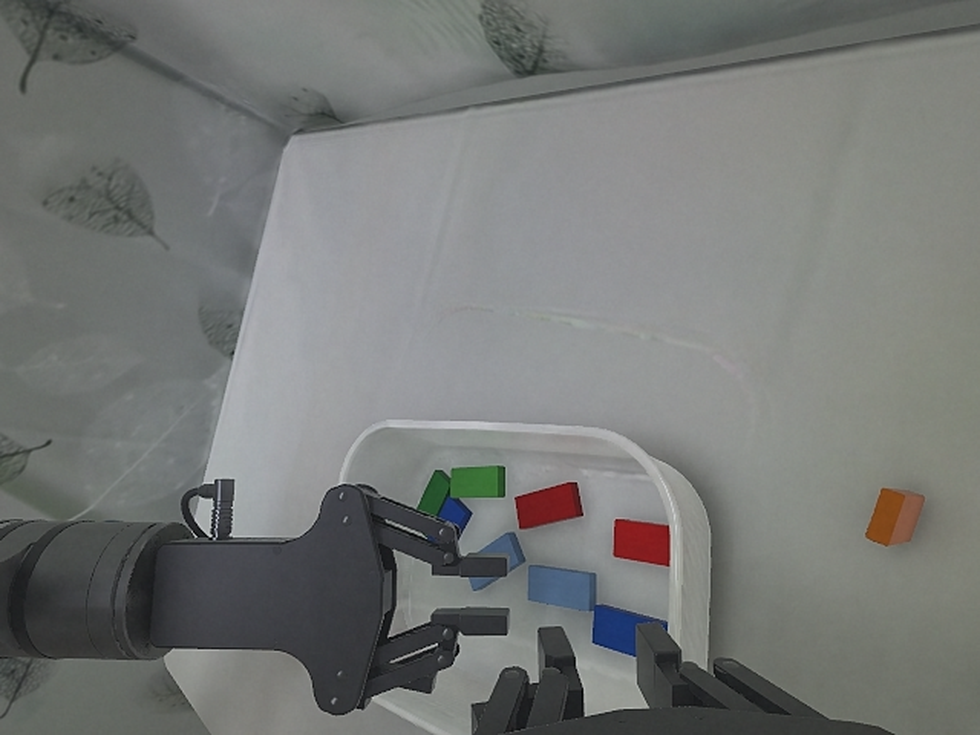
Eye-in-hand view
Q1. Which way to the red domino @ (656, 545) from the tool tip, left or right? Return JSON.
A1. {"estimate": "right"}

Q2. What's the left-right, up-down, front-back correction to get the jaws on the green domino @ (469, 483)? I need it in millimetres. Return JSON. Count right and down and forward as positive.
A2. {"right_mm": -34, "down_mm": -9, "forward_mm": 226}

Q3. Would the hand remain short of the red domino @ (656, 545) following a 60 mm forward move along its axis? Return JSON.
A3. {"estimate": true}

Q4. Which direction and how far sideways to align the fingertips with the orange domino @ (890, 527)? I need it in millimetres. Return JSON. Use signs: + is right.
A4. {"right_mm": 112}

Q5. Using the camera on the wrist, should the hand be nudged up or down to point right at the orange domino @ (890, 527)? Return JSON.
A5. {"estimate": "up"}

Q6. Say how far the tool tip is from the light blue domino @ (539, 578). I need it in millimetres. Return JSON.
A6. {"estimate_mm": 179}

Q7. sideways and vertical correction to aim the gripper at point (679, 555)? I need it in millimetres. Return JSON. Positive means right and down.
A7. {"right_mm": 48, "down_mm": -9}

